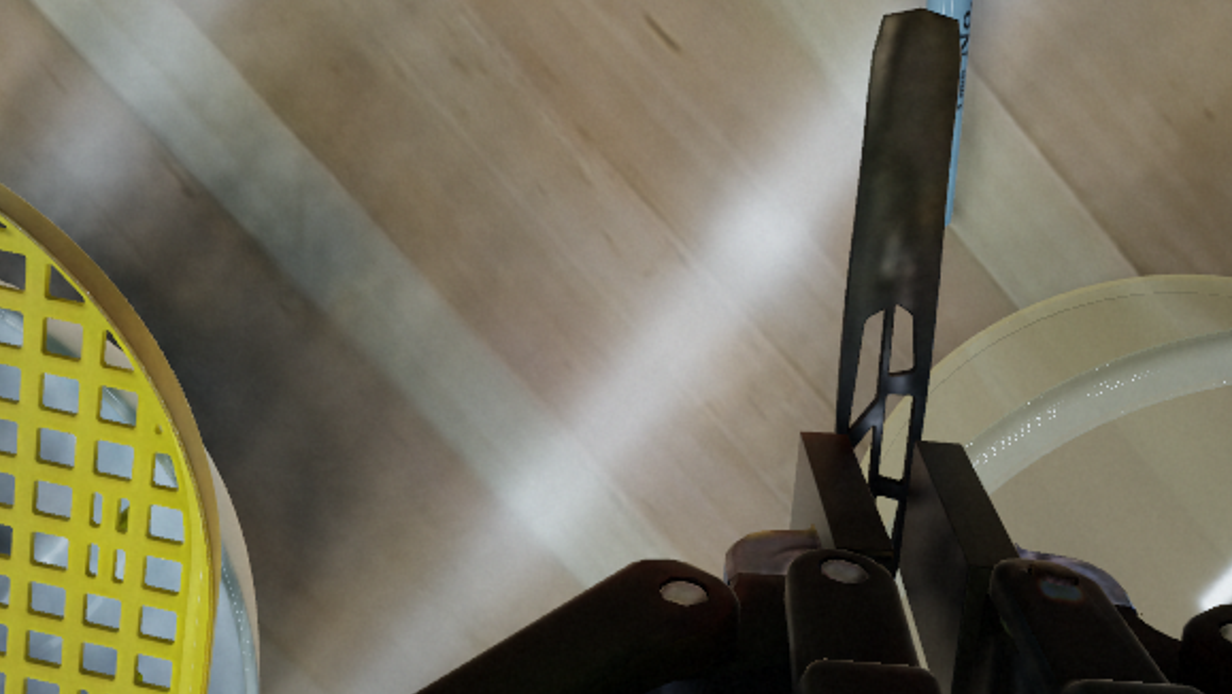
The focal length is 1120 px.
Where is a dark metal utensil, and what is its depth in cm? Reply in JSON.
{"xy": [911, 282], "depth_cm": 16.0}
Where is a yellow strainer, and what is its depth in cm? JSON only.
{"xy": [98, 318], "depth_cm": 19.7}
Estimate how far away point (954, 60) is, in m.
0.155
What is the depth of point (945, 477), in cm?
15.1
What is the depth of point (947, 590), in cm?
13.7
